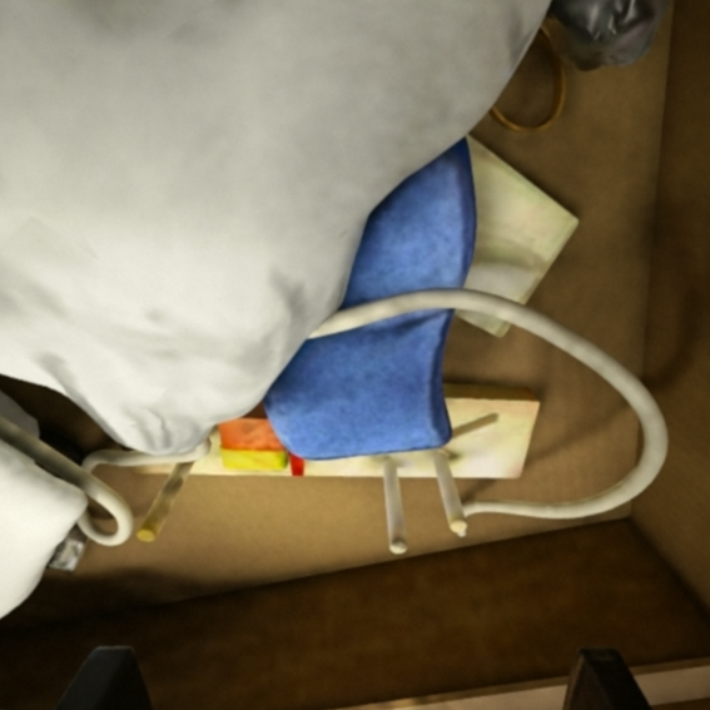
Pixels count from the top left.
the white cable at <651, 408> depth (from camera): 11.0 cm
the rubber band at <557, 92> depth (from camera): 11.9 cm
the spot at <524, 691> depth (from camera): 17.1 cm
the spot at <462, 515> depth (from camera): 15.5 cm
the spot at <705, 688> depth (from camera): 16.0 cm
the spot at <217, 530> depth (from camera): 23.5 cm
